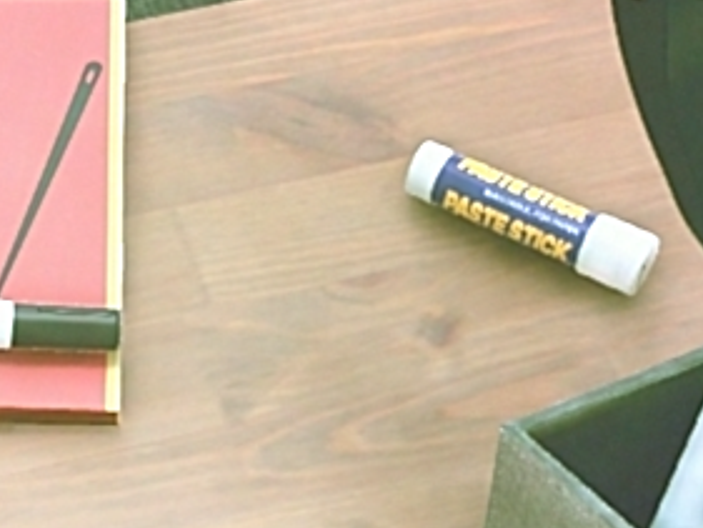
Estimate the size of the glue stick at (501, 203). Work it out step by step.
True size ≈ 6.3 cm
Edges: (412, 164), (584, 240)
Size in the image = √((584 - 412)² + (240 - 164)²) = 188 px
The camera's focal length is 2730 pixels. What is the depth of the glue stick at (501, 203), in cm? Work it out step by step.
Depth = focal length · true size / size in the image = 2730 · 6.3 / 188 = 91.5 cm
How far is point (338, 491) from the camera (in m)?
0.851
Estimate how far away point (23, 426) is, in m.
0.866
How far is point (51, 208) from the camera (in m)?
0.905
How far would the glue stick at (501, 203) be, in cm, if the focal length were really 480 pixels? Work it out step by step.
Depth = focal length · true size / size in the image = 480 · 6.3 / 188 = 16.1 cm
